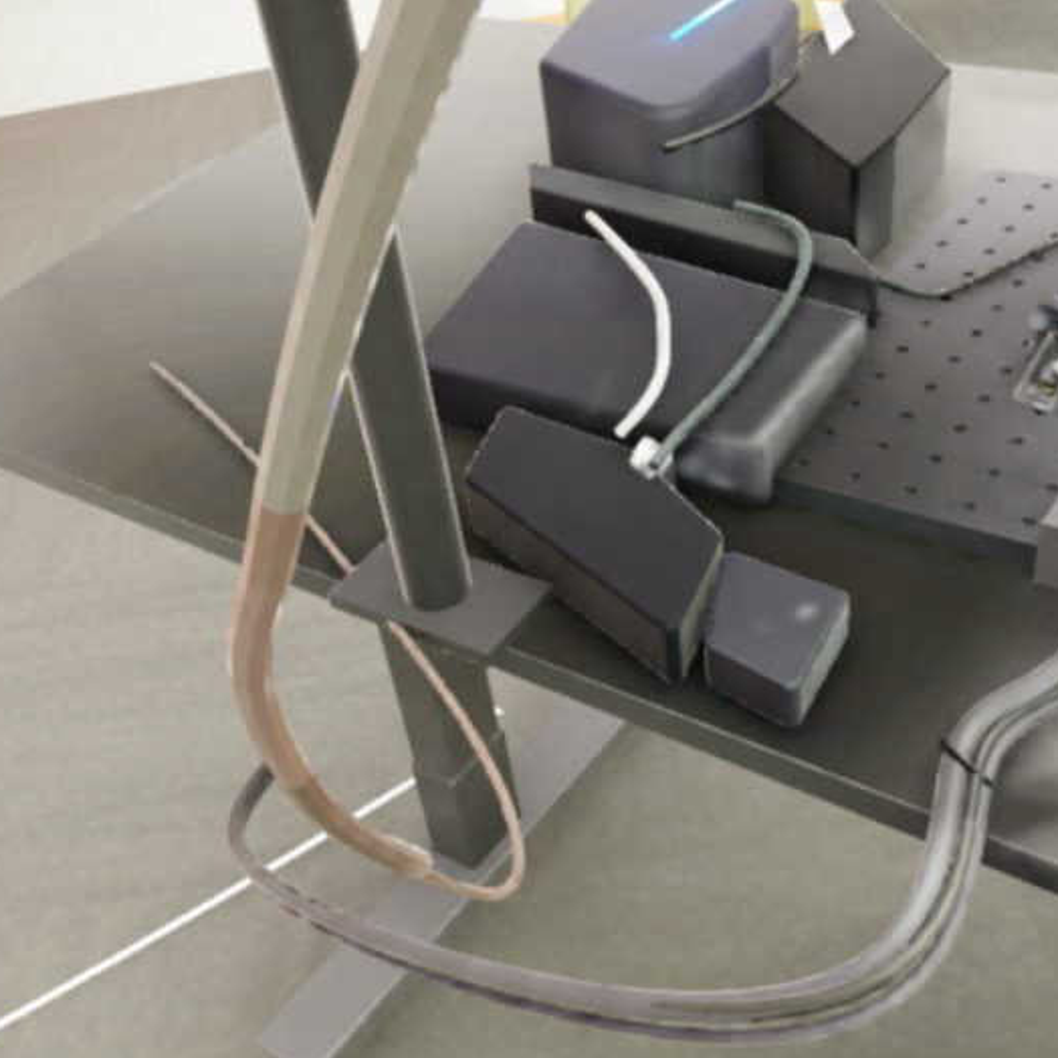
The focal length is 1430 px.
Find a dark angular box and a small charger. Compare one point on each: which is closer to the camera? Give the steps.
Dark angular box: at (517, 491), depth ≈ 62.7 cm
Small charger: at (766, 655), depth ≈ 54.0 cm
Comparison: 54.0 < 62.7
Closer to the camera: small charger
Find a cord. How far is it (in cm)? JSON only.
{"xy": [721, 1038], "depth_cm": 50.9}
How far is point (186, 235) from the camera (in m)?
0.946
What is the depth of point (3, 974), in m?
1.487
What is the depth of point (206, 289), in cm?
88.5
